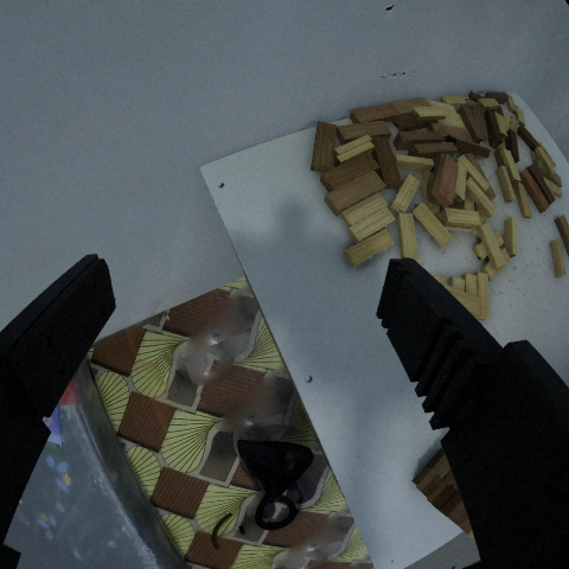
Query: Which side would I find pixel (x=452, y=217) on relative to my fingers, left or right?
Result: right
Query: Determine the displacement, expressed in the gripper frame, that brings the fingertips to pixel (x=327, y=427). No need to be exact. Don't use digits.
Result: right: seven centimetres, then down: twenty centimetres, then forward: nine centimetres
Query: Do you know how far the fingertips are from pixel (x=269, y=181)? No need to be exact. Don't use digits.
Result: twenty-five centimetres
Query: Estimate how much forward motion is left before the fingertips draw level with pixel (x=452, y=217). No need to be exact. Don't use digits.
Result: twenty centimetres
